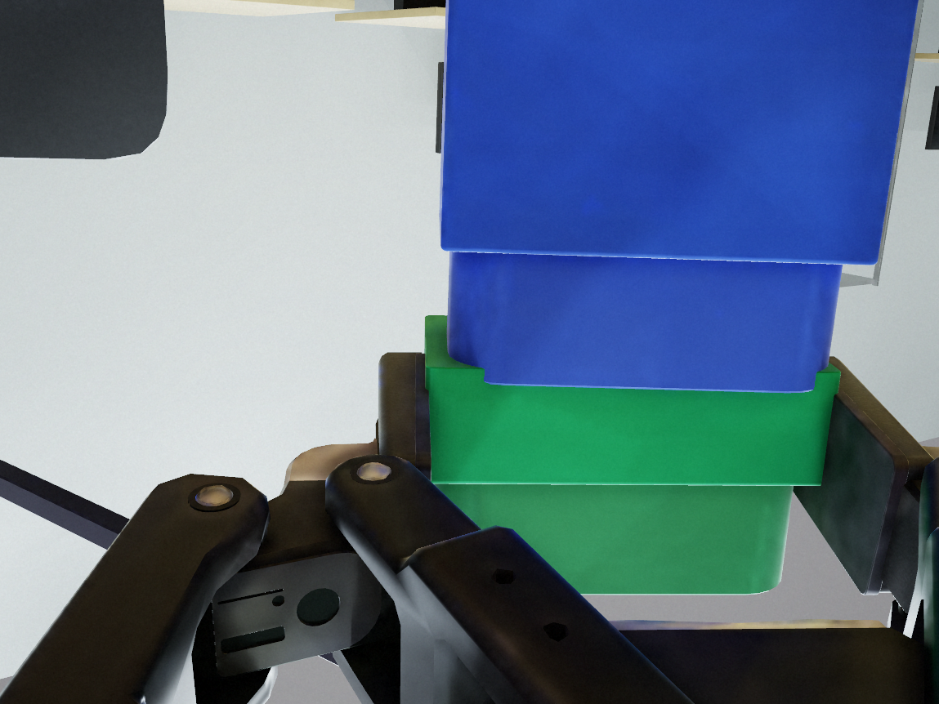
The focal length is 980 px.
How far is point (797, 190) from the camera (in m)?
0.138
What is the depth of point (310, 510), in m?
0.121
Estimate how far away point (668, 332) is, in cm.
14.5
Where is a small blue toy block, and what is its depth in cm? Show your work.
Pixel: (756, 125)
Endpoints: (440, 173), (888, 193)
Apparent size = √((888 − 440)² + (193 − 173)²) = 448 px
Actual size ≈ 6.3 cm
Depth = focal length × actual size ÷ apparent size = 980 × 6.3 ÷ 448 = 13.8 cm
